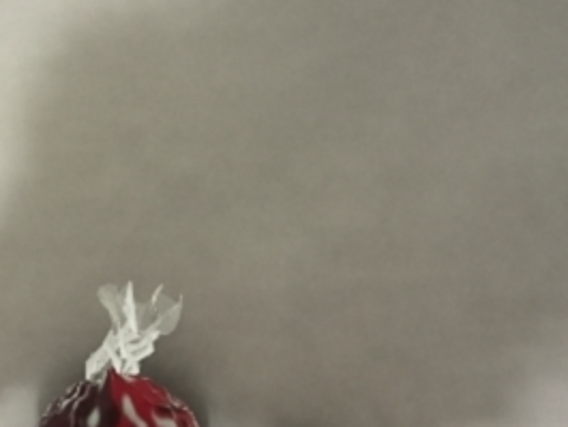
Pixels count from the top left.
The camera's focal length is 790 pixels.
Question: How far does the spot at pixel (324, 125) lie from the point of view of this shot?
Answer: 12.1 centimeters.

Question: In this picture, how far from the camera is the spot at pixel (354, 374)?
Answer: 12.3 centimeters.

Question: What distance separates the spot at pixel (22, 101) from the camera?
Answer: 12.1 centimeters.

